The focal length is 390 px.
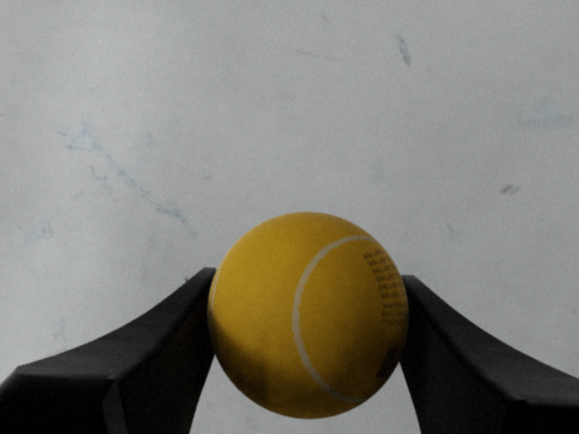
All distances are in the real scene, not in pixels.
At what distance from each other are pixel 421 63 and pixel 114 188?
0.202 metres

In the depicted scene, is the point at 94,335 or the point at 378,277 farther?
the point at 94,335

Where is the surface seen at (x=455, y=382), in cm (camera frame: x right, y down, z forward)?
(3.4, 3.4, 7.9)

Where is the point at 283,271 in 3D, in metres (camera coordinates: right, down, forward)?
(-0.002, 0.013, 0.091)

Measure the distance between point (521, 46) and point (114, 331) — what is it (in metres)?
0.258

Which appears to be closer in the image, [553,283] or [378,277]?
[378,277]

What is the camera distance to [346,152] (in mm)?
232

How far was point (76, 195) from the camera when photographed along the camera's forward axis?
23.8cm

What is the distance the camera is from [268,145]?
9.20 inches

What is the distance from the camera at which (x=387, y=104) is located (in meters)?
0.231

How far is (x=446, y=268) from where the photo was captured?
23.2 cm

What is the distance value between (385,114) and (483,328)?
0.462ft

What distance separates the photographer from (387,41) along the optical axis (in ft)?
0.755

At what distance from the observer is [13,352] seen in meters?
0.242

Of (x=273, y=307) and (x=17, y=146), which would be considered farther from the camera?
(x=17, y=146)

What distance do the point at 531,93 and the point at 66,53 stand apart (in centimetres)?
28.2

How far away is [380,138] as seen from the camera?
0.759 ft

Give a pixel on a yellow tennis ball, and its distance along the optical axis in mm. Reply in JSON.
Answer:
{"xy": [313, 321], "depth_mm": 87}
